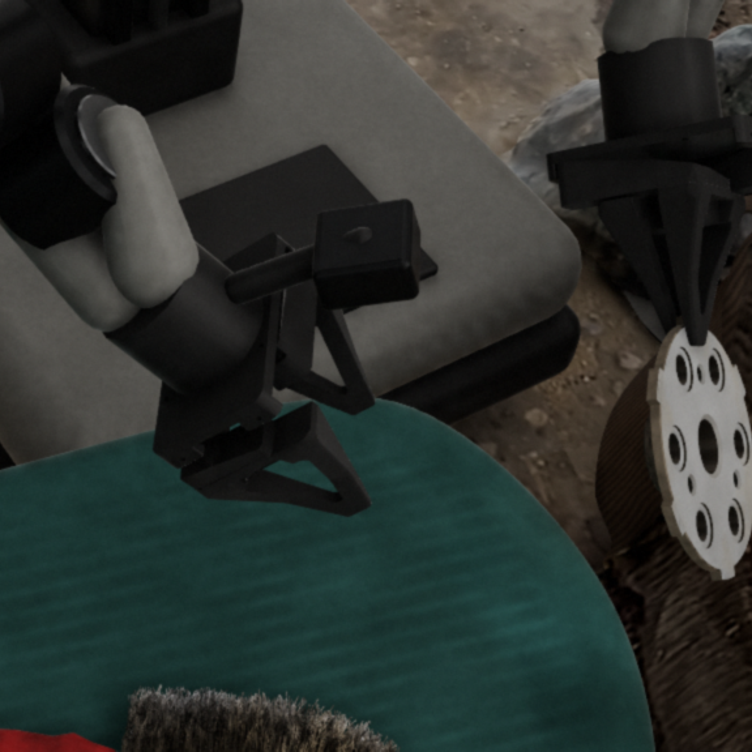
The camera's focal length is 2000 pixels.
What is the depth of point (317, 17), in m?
1.65
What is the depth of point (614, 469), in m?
1.60
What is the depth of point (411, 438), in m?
1.12
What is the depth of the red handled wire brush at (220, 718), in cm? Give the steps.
True span ≈ 10.9 cm
Endpoints: (127, 718), (349, 718)
Span in pixels = 349 − 127 = 222 px
Distance = focal length × true span ÷ span in pixels = 2000 × 10.9 ÷ 222 = 98.2 cm
